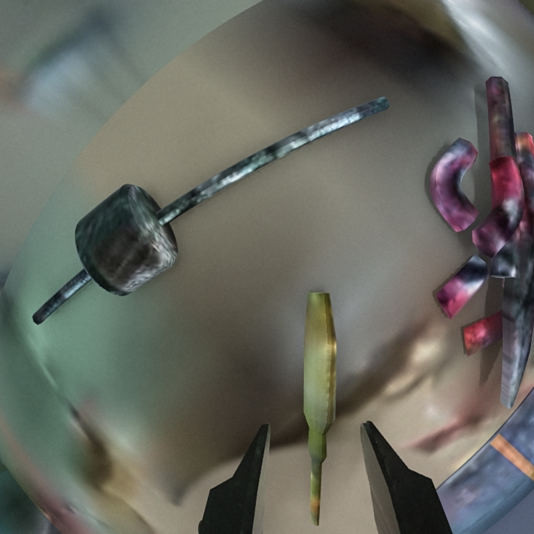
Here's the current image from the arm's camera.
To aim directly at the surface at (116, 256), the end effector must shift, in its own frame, up.
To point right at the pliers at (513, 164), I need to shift 8 cm right and 10 cm up.
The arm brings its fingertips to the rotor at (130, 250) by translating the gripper 6 cm left, 6 cm up and 1 cm forward.
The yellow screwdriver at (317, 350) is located 3 cm from the end effector's fingertips.
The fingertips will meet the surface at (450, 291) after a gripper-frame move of 6 cm right, 4 cm up and 3 cm forward.
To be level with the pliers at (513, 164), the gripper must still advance 2 cm.
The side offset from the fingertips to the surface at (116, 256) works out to 7 cm left.
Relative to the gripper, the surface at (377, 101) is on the right.
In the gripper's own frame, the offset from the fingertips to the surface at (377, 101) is 3 cm right, 12 cm up and 5 cm forward.
